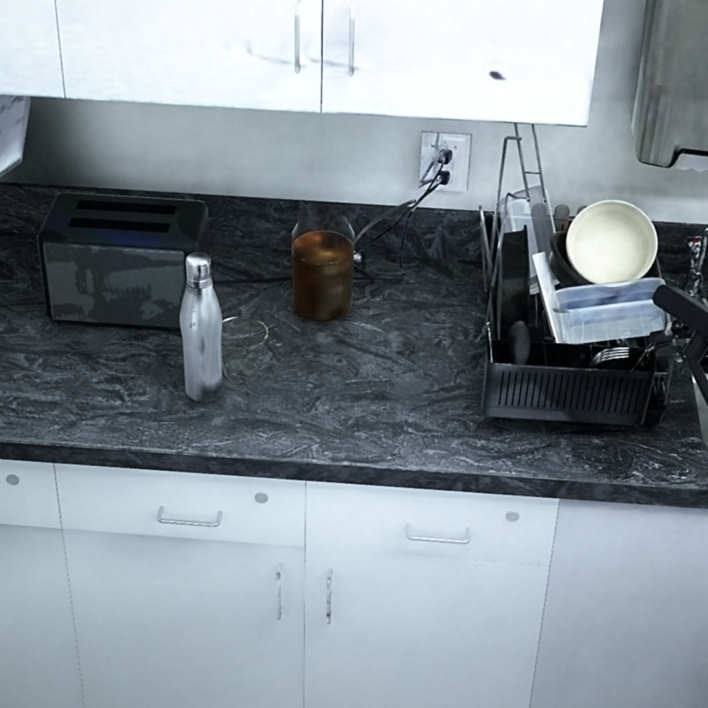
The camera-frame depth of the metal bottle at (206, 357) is 2.40 m.
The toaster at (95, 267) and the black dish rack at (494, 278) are 0.67 m apart.
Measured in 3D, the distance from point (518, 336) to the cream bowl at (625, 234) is 0.37 m.
